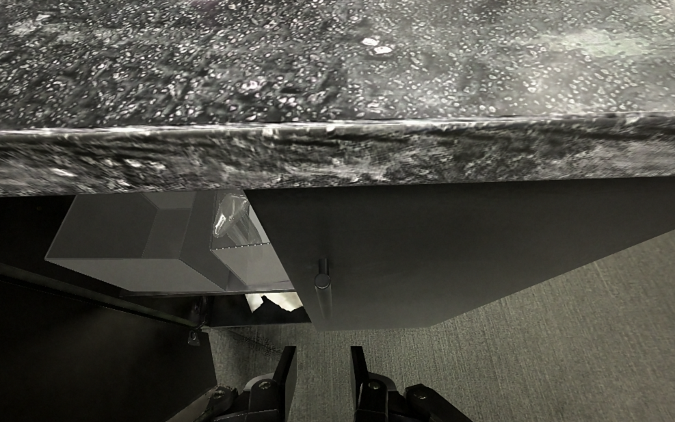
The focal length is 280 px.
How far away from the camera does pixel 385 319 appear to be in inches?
23.75

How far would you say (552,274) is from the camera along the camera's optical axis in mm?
321

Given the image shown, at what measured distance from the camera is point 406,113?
0.093 meters

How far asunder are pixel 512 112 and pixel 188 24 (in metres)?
0.131

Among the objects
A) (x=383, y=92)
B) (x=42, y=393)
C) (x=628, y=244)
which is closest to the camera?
(x=383, y=92)

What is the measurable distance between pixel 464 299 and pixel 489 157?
0.384 m

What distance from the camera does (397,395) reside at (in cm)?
12.5

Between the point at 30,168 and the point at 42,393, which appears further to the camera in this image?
the point at 42,393

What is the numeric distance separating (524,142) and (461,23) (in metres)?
0.059

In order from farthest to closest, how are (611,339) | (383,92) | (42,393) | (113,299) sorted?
(611,339)
(113,299)
(42,393)
(383,92)

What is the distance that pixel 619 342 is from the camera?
2.803ft

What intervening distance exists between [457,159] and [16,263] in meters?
0.432

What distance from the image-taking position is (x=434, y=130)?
9.4 cm

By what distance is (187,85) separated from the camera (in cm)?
9.9

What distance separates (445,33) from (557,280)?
1.118 meters

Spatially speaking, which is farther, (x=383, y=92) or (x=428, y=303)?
(x=428, y=303)

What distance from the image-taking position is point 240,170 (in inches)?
4.24

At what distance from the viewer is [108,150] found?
9.5 centimetres

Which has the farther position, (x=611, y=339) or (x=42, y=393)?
(x=611, y=339)

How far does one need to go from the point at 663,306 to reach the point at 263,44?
1.384 meters

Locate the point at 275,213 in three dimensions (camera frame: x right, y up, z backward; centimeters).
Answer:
(-3.7, -0.2, -16.9)

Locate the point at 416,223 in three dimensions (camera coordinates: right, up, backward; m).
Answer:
(0.053, -0.009, -0.190)

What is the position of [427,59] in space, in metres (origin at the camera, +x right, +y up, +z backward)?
(0.034, 0.057, -0.107)
